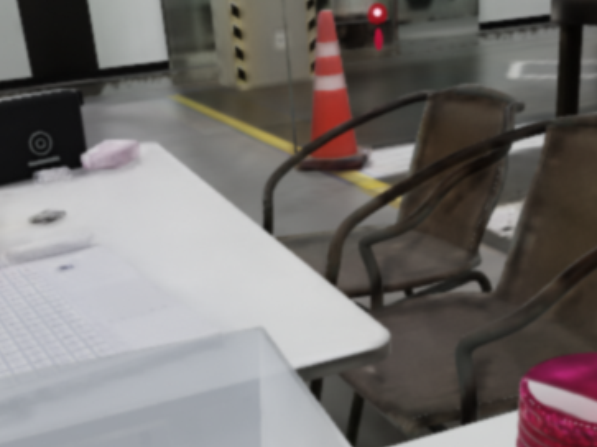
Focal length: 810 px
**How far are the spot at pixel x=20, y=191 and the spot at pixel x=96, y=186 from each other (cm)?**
roughly 14.1 cm

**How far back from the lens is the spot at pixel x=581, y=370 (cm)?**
roughly 18.0 cm

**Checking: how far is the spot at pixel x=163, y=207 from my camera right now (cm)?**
roughly 128.7 cm

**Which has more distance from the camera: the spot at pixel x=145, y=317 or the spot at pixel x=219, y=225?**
the spot at pixel x=219, y=225

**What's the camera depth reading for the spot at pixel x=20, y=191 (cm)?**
roughly 147.8 cm

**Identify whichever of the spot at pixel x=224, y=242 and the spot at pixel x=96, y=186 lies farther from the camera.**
the spot at pixel x=96, y=186

